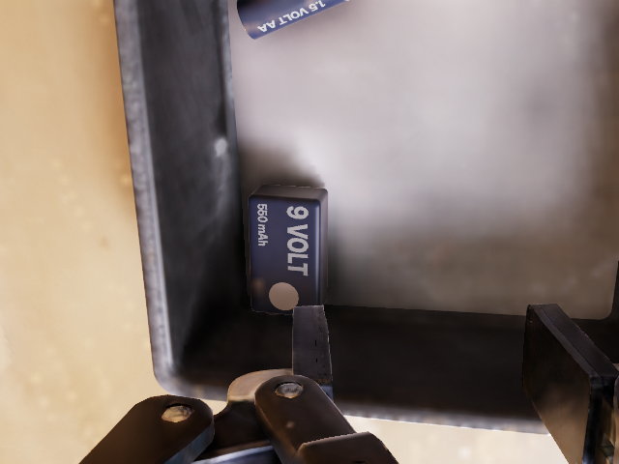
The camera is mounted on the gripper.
<question>Estimate the real-world distance between the spot at pixel (410,60) and the spot at pixel (361,200).</question>
<answer>about 0.052 m</answer>
<question>What distance separates the spot at pixel (455,368) from the camera?</question>
<answer>about 0.246 m</answer>
<question>the camera and the block battery at (302,242) less than 0.5 m apart? Reply YES or NO.</question>
<answer>YES</answer>
<question>How far off is the spot at pixel (361,200) from whoever took this picture?</question>
<answer>about 0.263 m</answer>
<question>Depth of the spot at pixel (375,197) from the viewer?</question>
<answer>about 0.261 m</answer>
<question>Give me the direct distance from the spot at pixel (496,293) to the block battery at (302,242).</question>
<answer>about 0.073 m</answer>
<question>What's the straight distance from the spot at pixel (177,320) over to the spot at pixel (375,197)?</question>
<answer>about 0.082 m</answer>
<question>How far does the spot at pixel (355,233) lie from the point of view of this shot?</question>
<answer>about 0.268 m</answer>
